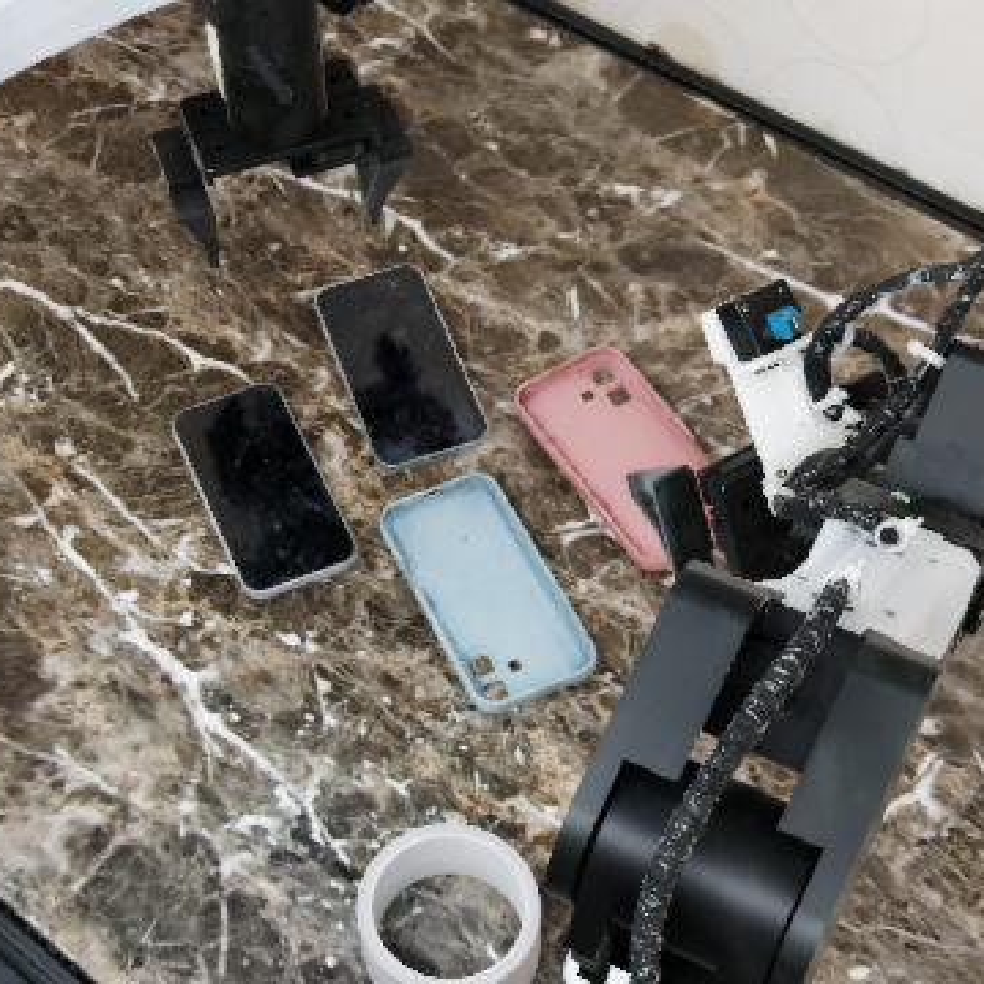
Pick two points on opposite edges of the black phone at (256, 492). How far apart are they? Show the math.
Real size ≈ 7.0 cm
Edges: (211, 513), (316, 466)
Apparent size = √((316 - 211)² + (513 - 466)²) = 115 px
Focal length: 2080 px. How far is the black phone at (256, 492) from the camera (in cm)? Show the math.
Depth = focal length × real size / apparent size = 2080 × 7.0 / 115 = 126.6 cm
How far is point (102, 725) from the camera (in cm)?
116.9
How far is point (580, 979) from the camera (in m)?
0.718
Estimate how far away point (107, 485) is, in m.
1.265
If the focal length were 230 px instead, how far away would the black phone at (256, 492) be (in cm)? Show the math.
Depth = focal length × real size / apparent size = 230 × 7.0 / 115 = 14.0 cm
